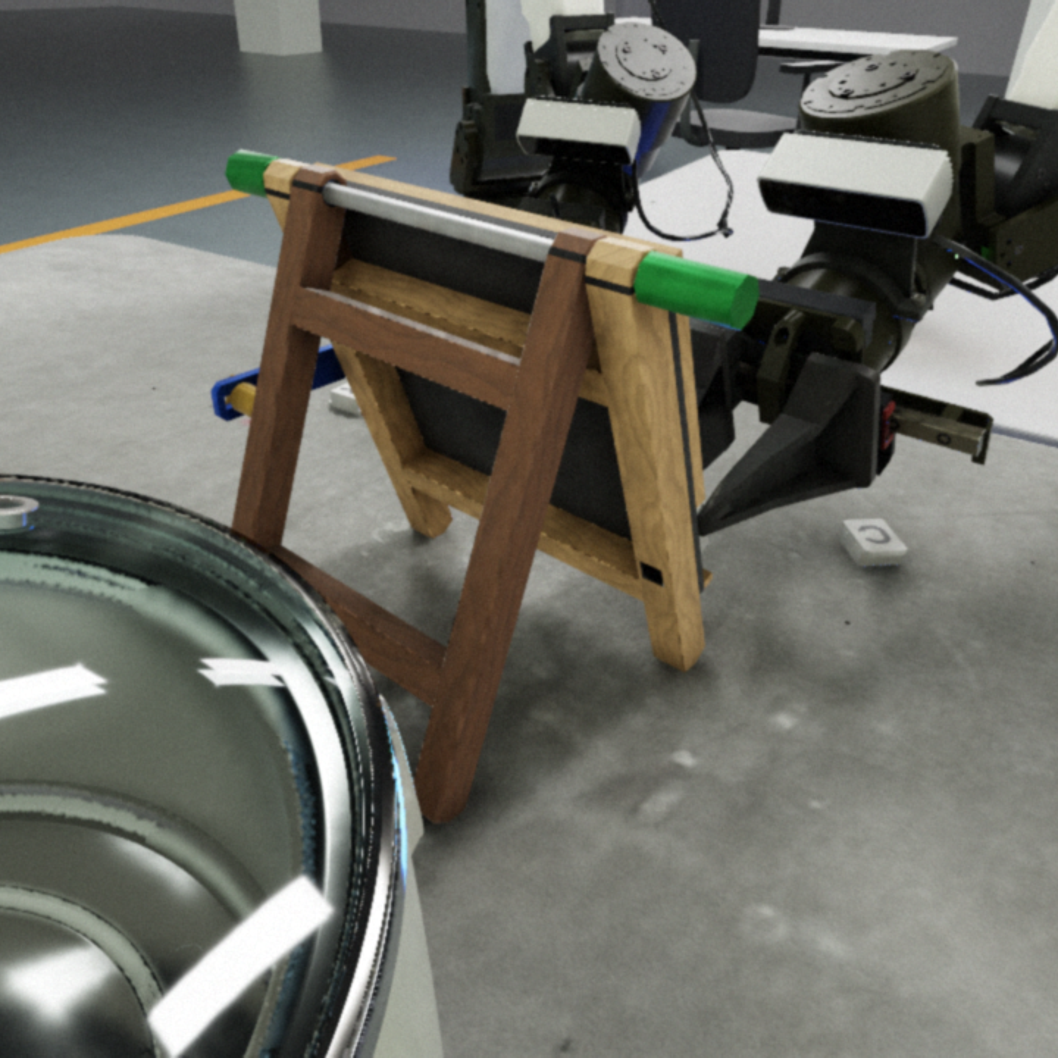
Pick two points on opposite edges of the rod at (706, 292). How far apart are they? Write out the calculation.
Physical size ≈ 3.3 cm
Opposite edges: (636, 275), (756, 305)
Size in the image = √((756 - 636)² + (305 - 275)²) = 124 px
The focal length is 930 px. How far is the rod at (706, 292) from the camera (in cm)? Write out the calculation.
Distance = focal length · physical size / size in the image = 930 · 3.3 / 124 = 24.8 cm
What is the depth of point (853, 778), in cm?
34.2
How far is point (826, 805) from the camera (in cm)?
33.0
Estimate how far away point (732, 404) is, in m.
0.411
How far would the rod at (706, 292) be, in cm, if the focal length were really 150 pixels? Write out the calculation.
Distance = focal length · physical size / size in the image = 150 · 3.3 / 124 = 4.0 cm
